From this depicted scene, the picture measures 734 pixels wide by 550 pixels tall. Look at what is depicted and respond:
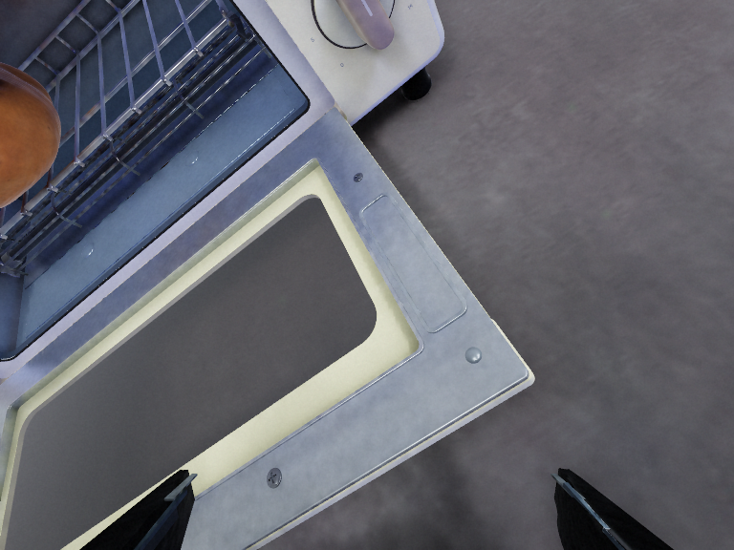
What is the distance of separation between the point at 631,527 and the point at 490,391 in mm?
39

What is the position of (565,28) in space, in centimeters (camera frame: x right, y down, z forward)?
(10.5, -13.1, 20.6)

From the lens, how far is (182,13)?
218mm

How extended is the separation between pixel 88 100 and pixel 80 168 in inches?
2.90

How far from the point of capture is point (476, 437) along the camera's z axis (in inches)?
6.00

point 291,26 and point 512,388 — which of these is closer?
point 512,388

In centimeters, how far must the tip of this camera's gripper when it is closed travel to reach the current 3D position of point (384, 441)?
1.4

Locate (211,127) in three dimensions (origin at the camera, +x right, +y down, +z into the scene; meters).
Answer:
(-0.102, -0.097, 0.258)

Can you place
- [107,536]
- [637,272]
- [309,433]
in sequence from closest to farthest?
[107,536] → [309,433] → [637,272]

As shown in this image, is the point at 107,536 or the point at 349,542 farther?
the point at 349,542

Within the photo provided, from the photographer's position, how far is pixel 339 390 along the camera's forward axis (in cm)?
13.5

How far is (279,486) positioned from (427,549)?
0.065 m

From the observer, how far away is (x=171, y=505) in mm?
89

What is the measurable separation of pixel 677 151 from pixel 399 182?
123 mm

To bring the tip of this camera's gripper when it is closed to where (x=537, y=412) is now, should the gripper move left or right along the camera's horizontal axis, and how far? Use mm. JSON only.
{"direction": "right", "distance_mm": 62}

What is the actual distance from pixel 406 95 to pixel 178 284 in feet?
0.560

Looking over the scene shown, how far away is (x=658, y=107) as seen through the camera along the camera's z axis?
168 mm

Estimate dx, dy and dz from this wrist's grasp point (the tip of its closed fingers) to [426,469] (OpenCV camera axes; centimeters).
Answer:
(2.2, 2.2, 5.4)

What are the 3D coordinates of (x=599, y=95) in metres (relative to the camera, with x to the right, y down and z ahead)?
(0.109, -0.084, 0.183)

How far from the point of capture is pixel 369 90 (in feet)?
0.651

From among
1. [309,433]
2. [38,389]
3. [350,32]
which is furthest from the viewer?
[38,389]

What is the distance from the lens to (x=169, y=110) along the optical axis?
0.873 feet

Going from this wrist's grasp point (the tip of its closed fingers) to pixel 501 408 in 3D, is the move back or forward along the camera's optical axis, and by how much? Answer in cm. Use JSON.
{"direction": "forward", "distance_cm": 5.0}

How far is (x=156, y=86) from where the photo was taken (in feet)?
0.654

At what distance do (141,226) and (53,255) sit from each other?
99mm

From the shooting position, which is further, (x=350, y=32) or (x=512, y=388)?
(x=350, y=32)

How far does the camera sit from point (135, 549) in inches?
3.08
